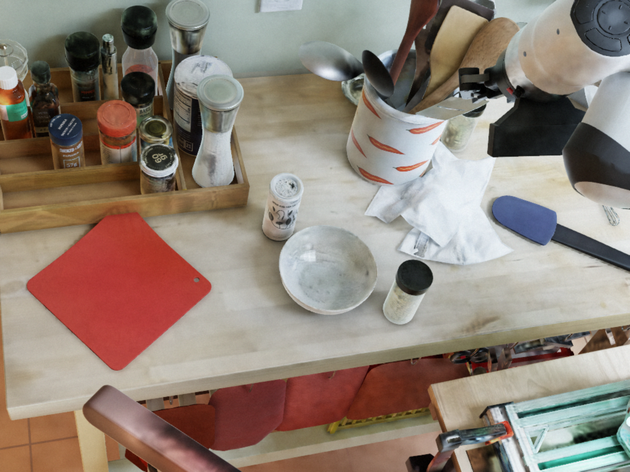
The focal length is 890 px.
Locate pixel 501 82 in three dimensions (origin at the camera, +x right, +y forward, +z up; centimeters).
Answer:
(20.8, 99.0, 17.1)

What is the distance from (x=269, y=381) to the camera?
1.368 metres

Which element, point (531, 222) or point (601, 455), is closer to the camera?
point (601, 455)

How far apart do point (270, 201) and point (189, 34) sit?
270 millimetres

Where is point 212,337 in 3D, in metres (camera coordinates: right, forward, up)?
(-0.143, 1.239, -0.142)

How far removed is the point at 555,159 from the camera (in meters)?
1.513

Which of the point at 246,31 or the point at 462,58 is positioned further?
the point at 246,31

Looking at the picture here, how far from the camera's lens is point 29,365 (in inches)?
46.32

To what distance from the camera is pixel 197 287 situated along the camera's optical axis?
1274 mm

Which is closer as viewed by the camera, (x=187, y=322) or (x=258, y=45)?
(x=187, y=322)

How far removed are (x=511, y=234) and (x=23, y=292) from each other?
29.25 inches

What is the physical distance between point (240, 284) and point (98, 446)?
41.0 centimetres

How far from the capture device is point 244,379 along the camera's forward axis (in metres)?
1.242

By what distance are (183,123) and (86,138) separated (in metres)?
0.149

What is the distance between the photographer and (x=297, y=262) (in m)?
1.305

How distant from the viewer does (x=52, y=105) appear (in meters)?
1.291

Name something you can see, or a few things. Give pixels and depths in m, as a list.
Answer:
- crumpled white sheet (421, 203): 1.358 m
- slim silver bottle (106, 53): 1.310 m
- blue spatula (524, 220): 1.425 m
- black lidded jar (81, 62): 1.306 m
- greyish-white bowl (345, 278): 1.313 m
- red mat (118, 322): 1.226 m

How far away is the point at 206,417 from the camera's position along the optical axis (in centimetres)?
137.6
